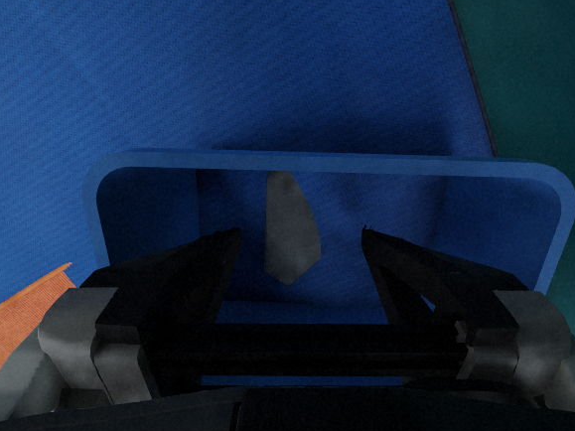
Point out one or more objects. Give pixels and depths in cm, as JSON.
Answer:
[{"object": "blue bin", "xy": [507, 205], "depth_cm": 12.2}]

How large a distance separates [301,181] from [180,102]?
7.9cm

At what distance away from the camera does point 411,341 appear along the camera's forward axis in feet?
0.277

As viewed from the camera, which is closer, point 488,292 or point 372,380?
point 488,292

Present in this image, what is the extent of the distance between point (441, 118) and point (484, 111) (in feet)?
0.064

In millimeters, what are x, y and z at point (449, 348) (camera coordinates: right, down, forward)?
(44, 36, 79)

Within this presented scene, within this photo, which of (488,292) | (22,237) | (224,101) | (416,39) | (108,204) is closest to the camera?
(488,292)

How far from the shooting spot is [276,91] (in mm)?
156

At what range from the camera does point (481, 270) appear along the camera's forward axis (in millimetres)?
93

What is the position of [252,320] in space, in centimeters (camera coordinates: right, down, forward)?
(-2.2, 6.7, 19.4)

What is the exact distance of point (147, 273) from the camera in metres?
0.092

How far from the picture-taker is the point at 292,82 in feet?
0.502

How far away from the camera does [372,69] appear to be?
0.146 meters

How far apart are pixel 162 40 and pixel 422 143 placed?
0.145 meters

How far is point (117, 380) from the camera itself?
0.263 feet

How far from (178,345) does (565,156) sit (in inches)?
6.84

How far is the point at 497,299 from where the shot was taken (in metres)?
0.080

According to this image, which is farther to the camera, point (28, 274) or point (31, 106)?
point (28, 274)
